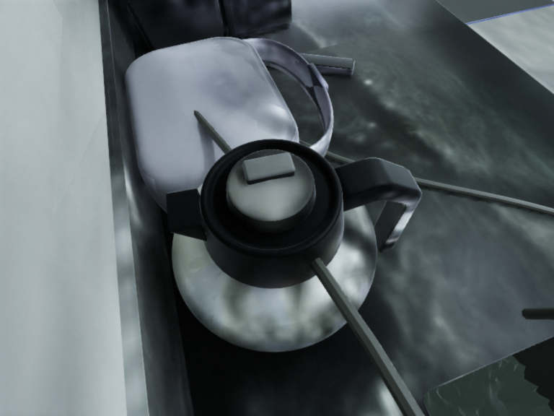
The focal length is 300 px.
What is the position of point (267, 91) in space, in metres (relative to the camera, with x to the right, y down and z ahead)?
(-0.011, -0.128, 0.331)

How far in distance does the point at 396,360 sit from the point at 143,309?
0.746ft

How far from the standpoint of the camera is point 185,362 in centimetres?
28.1

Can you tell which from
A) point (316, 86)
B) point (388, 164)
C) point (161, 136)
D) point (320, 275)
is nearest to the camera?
point (320, 275)

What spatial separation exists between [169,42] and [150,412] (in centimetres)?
53.8

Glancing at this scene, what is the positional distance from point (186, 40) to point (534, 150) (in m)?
0.560

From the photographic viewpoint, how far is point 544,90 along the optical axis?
1.532 feet

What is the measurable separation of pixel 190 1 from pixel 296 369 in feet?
1.769

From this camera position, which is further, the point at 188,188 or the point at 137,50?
the point at 137,50

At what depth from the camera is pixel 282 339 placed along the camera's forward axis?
7.73 inches

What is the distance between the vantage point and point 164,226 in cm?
35.8

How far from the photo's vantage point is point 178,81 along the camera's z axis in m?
0.333

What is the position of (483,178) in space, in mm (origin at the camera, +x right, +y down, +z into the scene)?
(263, -37, 384)

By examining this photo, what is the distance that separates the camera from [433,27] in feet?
1.847

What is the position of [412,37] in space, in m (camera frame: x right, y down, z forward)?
(0.245, -0.308, 0.546)

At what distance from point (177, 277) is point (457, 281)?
0.282 metres

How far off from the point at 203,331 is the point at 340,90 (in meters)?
0.395

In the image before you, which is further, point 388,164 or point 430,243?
point 430,243

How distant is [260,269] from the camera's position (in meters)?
0.175

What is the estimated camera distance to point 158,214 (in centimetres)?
35.1

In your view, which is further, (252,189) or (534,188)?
(534,188)

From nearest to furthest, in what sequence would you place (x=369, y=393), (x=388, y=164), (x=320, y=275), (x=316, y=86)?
1. (x=320, y=275)
2. (x=388, y=164)
3. (x=369, y=393)
4. (x=316, y=86)

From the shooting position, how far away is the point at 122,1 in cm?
58.6
